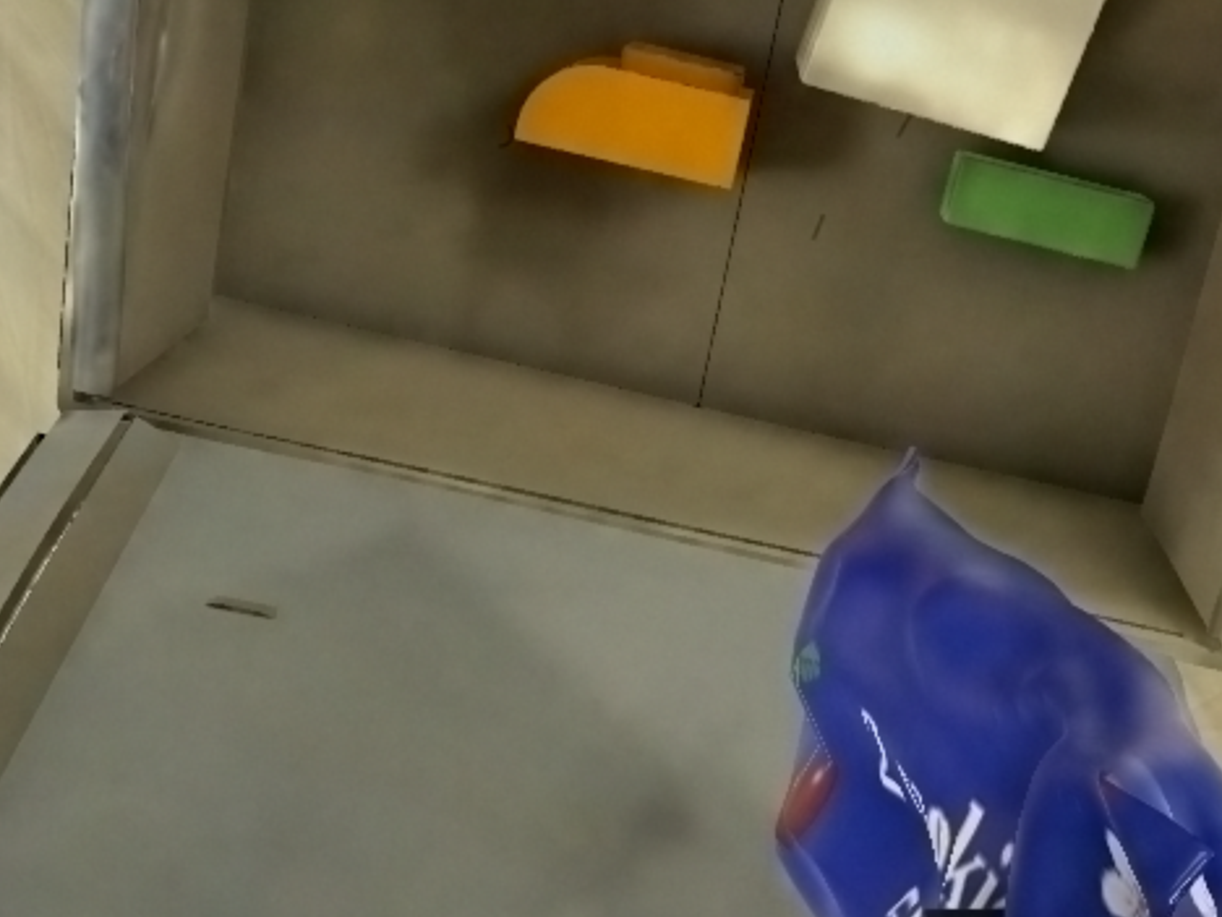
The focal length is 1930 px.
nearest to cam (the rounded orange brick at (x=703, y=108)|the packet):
the packet
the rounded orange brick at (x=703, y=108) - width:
2.6 cm
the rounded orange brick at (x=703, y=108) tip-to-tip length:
4.4 cm
